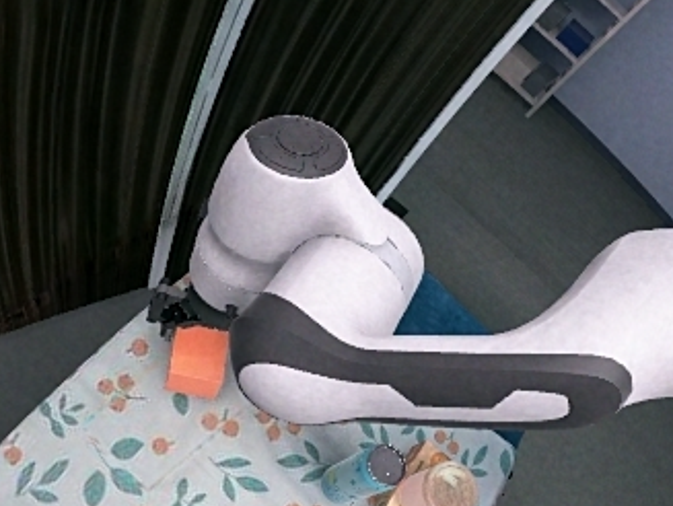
Operator: Where along the depth axis is the light blue drink can at (375, 463), counting from the camera, in inches?
Robot: about 21 in
Operator: Of the two, point (151, 377) and point (17, 297), which one is farther back?
Robot: point (17, 297)
Operator: Does point (398, 153) lie farther from the camera than point (338, 190)?
Robot: yes
Operator: Of point (248, 75) and point (344, 192), which is a longer way from the camera?
Robot: point (248, 75)
Operator: Judging from the image, how far is the light blue drink can at (375, 463) from point (398, 153), in inches?
Robot: about 30 in
Operator: Point (122, 449) is how far from the camera, in inches?
Robot: about 22 in
